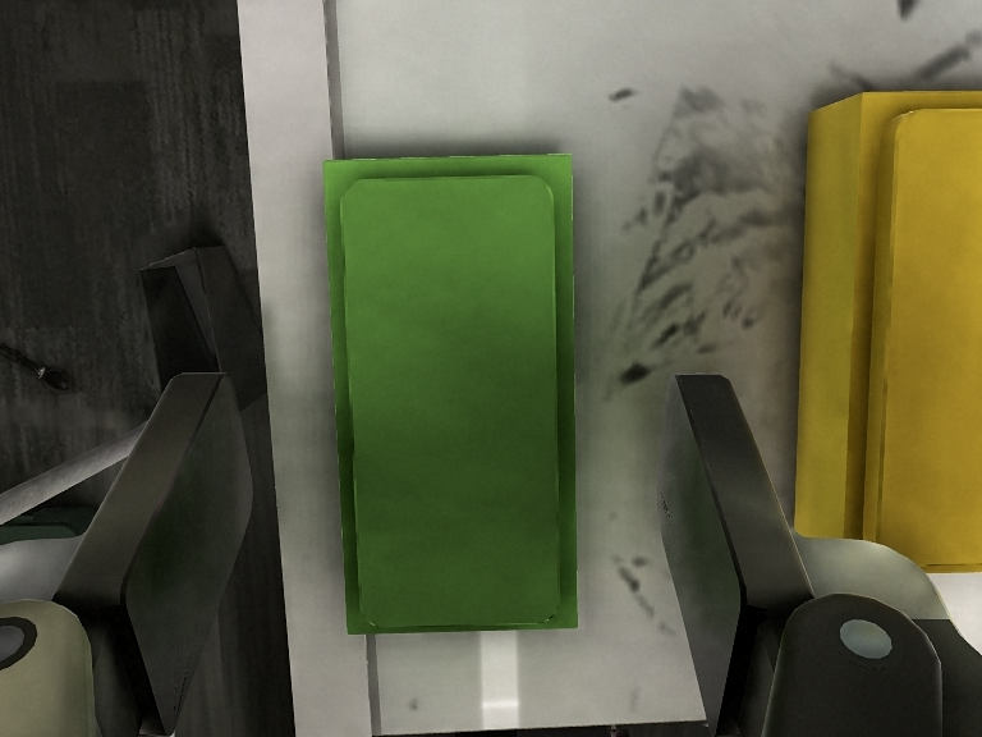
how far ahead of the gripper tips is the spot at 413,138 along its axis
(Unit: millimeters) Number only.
35
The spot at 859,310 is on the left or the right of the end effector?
right
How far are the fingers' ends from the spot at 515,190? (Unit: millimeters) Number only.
31
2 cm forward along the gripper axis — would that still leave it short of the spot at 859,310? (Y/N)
N
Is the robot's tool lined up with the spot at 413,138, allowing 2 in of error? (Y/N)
Y
